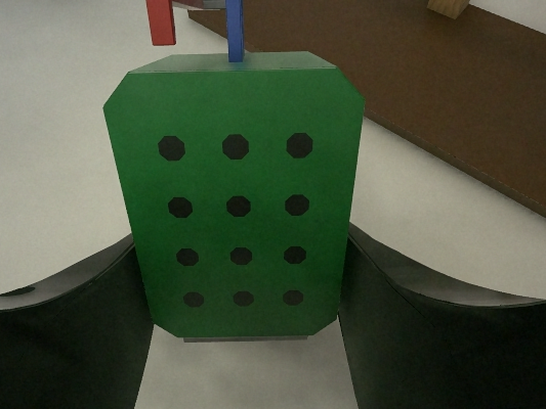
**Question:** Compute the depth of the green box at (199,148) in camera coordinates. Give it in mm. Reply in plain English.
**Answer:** Close to 89 mm.

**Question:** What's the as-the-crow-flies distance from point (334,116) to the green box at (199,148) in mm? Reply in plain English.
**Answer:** Estimated: 36 mm.

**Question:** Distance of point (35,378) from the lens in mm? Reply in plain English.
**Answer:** The depth is 63 mm.

